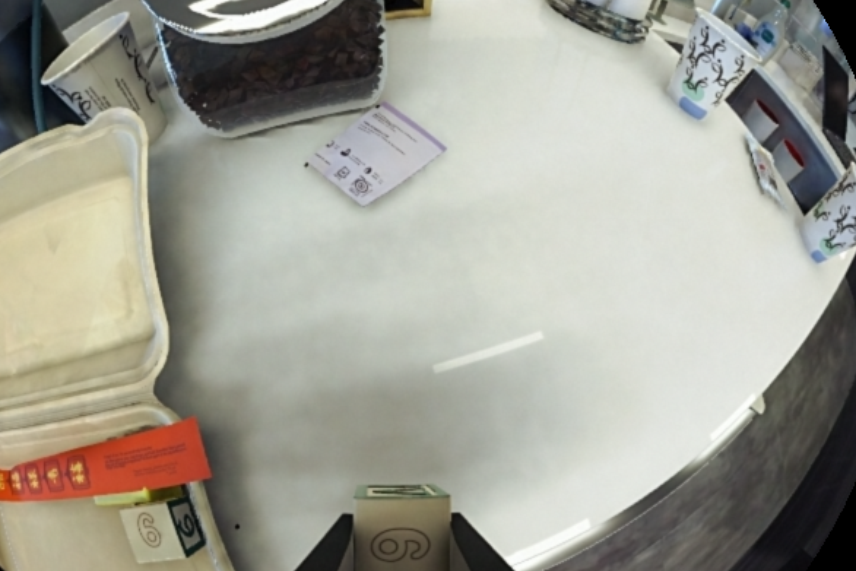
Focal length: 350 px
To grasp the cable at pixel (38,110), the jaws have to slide left.
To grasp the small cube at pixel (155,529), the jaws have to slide left.
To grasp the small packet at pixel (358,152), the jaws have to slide left.
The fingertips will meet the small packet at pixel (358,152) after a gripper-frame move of 23 mm left, 148 mm up and 147 mm forward.
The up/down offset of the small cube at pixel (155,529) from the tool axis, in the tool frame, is 37 mm down.
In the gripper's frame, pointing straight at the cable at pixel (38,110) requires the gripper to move up.
